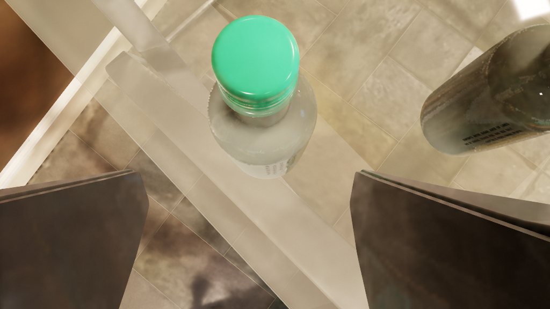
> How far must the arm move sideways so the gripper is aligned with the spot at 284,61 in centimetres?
0.9 to the right
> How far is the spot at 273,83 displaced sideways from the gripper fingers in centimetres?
0.5 to the right
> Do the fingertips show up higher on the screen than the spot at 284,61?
no
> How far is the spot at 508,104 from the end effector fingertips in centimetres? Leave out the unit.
13.9
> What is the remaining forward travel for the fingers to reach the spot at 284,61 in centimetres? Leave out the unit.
4.0
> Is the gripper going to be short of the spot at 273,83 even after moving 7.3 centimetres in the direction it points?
no
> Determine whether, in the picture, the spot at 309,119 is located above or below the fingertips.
above
